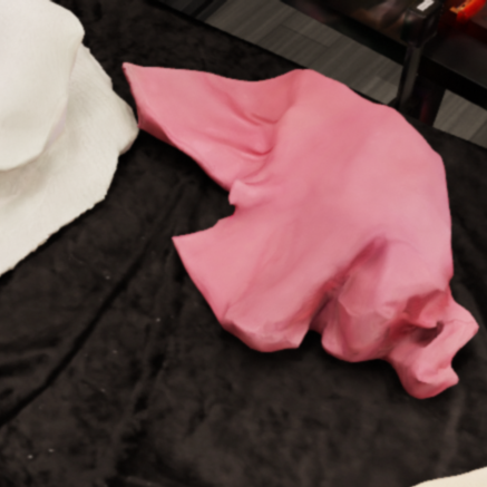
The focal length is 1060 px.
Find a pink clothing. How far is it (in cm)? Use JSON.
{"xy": [284, 156], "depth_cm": 67.1}
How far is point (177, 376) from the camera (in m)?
0.604
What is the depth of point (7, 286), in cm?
63.3
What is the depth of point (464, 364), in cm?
62.8
